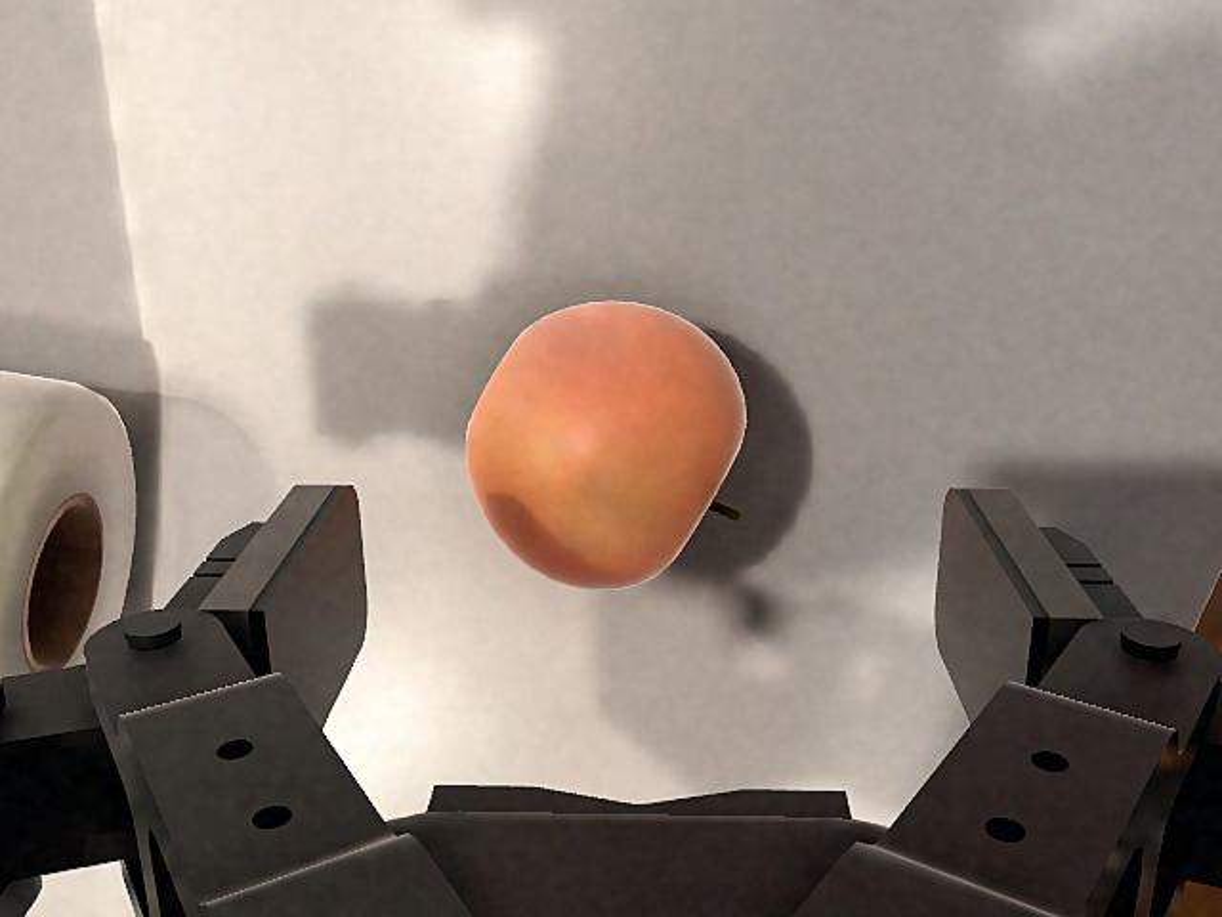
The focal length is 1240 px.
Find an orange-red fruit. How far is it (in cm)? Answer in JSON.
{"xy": [602, 469], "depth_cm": 18.0}
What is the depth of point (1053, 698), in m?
0.092
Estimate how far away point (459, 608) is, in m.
0.242
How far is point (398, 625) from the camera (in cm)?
24.4
